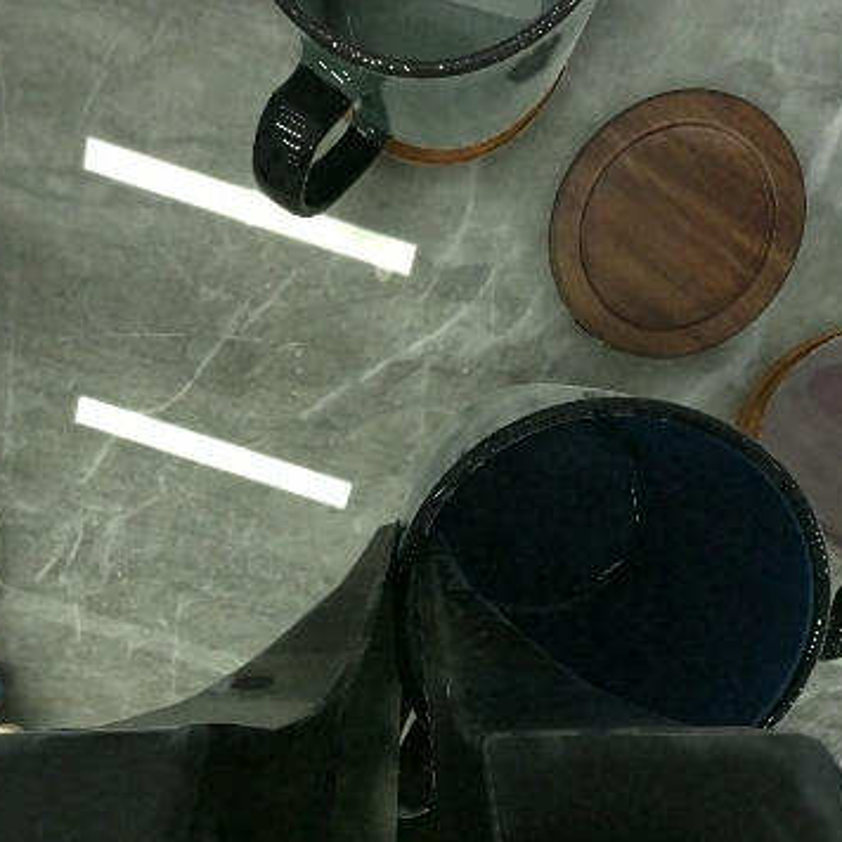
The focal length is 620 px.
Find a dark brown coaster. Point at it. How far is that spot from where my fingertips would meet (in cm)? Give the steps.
Where the fingertips would meet: at (400, 515), depth: about 13.9 cm
Dark brown coaster: at (675, 195), depth: about 22.2 cm
Ahead = object depth - fingertip depth = 22.2 - 13.9 = 8.3 cm
Right of the fingertips: about 9.6 cm
Down from the fingertips: about -11.2 cm
Distance = sqrt(ahead^2 + right^2 + down^2) = sqrt(8.3^2 + 9.6^2 + (-11.2)^2) = 16.9 cm
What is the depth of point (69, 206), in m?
0.236
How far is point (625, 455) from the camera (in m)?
0.193
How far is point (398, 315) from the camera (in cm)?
24.4
